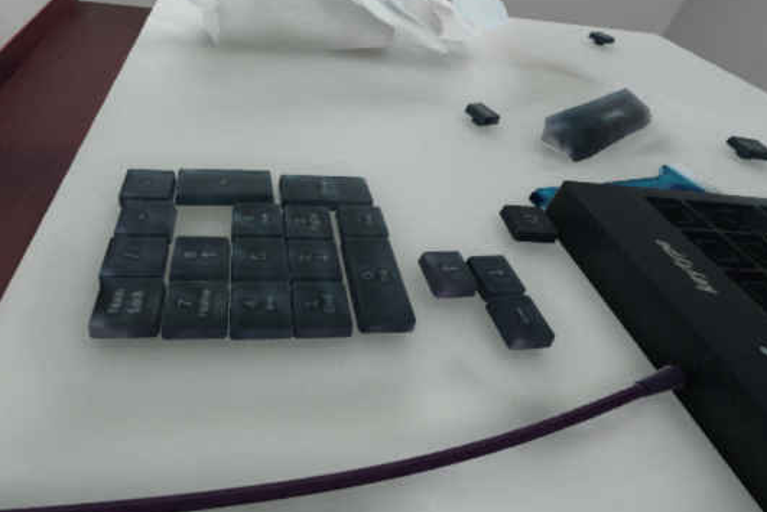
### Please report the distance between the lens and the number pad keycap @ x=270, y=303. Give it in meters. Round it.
0.12 m

